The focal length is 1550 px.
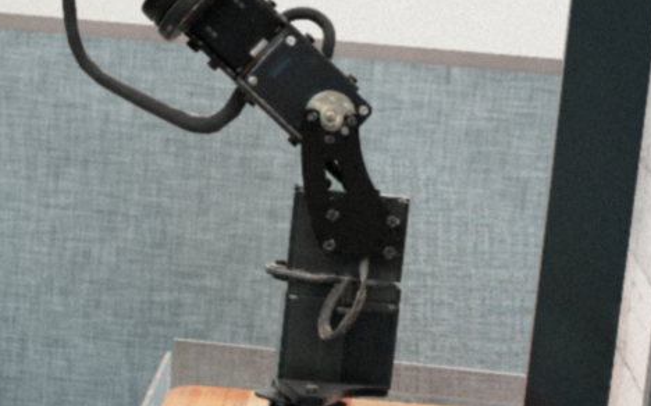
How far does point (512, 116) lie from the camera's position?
3.096 ft

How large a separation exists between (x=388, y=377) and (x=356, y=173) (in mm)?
85

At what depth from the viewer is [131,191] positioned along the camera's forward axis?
0.96m

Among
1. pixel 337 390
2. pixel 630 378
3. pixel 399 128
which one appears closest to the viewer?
pixel 337 390

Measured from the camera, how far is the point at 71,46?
0.66 meters

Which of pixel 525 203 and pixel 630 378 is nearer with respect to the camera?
pixel 630 378

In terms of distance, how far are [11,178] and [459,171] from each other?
27.8 cm

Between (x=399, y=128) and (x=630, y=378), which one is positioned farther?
(x=399, y=128)

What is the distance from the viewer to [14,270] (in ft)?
3.20

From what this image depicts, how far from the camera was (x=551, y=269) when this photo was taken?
85.2 centimetres

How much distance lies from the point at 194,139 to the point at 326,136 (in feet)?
1.15

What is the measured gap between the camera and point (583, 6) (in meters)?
0.82

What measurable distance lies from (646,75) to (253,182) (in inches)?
10.09

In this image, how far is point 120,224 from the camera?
96.7 centimetres

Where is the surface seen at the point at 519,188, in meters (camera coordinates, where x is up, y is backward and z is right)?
(0.009, -0.952, 0.119)

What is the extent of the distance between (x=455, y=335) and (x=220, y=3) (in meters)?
0.41

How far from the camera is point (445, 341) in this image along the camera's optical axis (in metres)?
0.97

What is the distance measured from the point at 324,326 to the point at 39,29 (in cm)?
40.6

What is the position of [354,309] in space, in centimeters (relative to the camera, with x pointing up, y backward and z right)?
(-4.1, -59.6, 1.1)

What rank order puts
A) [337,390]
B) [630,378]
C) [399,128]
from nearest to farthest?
[337,390] → [630,378] → [399,128]

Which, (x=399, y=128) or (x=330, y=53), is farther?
(x=399, y=128)

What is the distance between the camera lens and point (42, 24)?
3.092ft

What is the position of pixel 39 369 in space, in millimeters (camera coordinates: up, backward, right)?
(-106, -988, -183)
